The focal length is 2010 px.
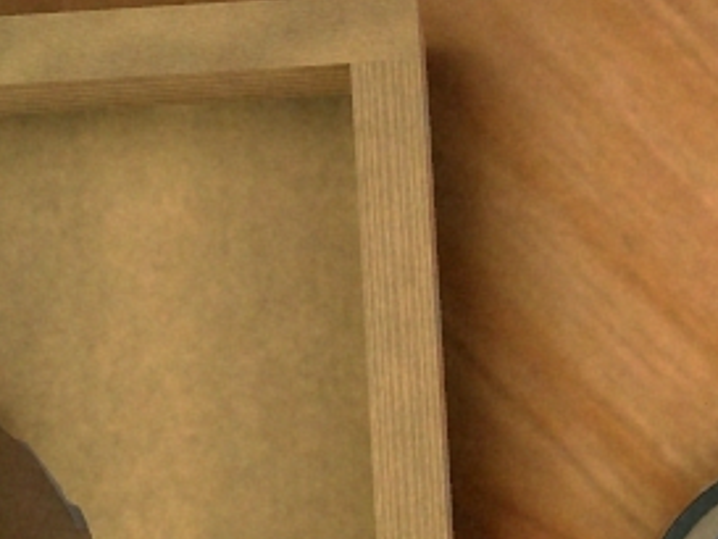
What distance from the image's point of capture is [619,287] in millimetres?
252

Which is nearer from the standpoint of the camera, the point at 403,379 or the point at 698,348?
the point at 403,379

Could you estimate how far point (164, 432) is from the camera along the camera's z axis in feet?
0.807

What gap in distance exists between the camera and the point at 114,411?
24.7cm

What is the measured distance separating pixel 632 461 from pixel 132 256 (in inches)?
2.64

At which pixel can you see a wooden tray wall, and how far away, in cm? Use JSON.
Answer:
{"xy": [382, 117], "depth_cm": 23.1}

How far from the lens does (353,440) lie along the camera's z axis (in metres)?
0.244

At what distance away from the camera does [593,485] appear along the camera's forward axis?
0.249m

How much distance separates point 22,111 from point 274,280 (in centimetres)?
3.7

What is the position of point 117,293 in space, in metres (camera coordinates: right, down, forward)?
(-0.030, 0.003, 0.248)

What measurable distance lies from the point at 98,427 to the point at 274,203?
0.035m

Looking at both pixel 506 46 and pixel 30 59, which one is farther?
pixel 506 46

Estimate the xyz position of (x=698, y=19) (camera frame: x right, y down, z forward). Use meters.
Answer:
(0.043, -0.032, 0.255)

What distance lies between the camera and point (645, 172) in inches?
9.98

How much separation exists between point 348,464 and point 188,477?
2.0cm

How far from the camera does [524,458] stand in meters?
0.250

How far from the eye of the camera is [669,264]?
25.2 centimetres
